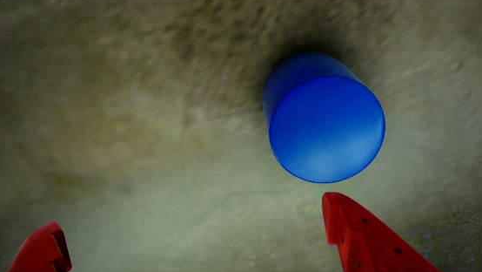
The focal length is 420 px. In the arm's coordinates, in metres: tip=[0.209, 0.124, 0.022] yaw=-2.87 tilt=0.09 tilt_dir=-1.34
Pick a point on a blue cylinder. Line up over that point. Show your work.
Blue cylinder: pixel (327, 123)
Going straight down, the gripper lands at: (247, 113)
Gap right in the image: about 0.024 m
Gap up in the image: about 0.008 m (measured in the arm's xy plane; from this camera angle, the point appears below the landing spot)
Image right, in the arm's axes = (cos(yaw), sin(yaw)) = (cos(-2.87), sin(-2.87)) = (-0.963, -0.268)
Image up, in the arm's axes = (-sin(yaw), cos(yaw)) = (0.268, -0.963)
Move = gap right * image right + gap up * image up = 0.024 * (-0.963, -0.268) + 0.008 * (0.268, -0.963) = (-0.021, -0.014) m
Goal = tip + move = (0.209, 0.124) + (-0.021, -0.014) = (0.188, 0.110) m
Length of the move = sqrt((-0.021)^2 + (-0.014)^2) = 0.025 m
Already lined up (within 0.02 m)? 0.025 >= 0.02, so no
